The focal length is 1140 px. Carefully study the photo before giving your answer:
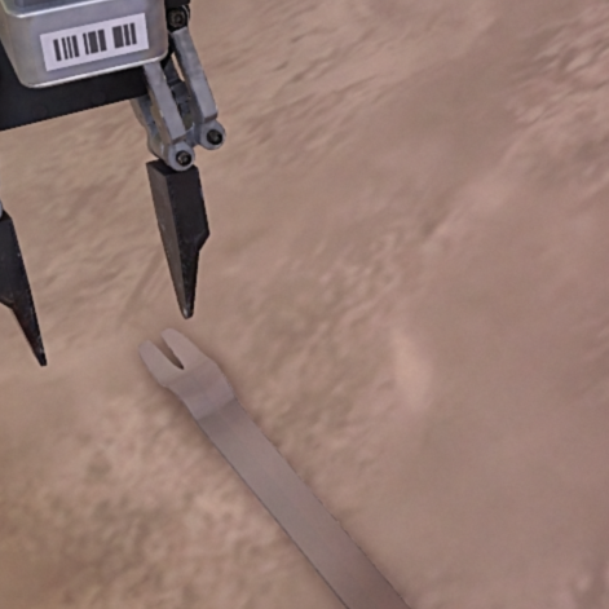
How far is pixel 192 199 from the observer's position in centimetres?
40.9

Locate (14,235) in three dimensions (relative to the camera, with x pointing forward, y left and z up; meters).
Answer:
(0.385, 0.096, 0.023)

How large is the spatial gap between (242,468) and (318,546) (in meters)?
0.053

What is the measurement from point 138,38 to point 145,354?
269 mm

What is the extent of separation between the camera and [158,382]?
1.797 ft

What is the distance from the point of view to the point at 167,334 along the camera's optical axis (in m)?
0.568

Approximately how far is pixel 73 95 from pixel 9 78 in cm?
2.1

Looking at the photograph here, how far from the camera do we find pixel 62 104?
37.5 cm

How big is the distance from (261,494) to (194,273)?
0.416ft

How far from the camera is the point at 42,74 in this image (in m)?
0.307

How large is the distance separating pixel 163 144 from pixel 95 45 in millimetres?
95

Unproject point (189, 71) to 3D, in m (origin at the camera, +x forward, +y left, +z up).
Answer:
(0.383, 0.038, 0.077)

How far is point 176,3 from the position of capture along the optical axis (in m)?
0.320

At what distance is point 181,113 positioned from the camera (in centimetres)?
41.3

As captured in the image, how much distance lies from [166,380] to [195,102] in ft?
0.618

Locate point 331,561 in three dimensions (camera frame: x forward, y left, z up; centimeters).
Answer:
(48.0, -1.2, -10.9)

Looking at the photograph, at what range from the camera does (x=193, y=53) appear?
1.252ft

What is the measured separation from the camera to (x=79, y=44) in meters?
0.305
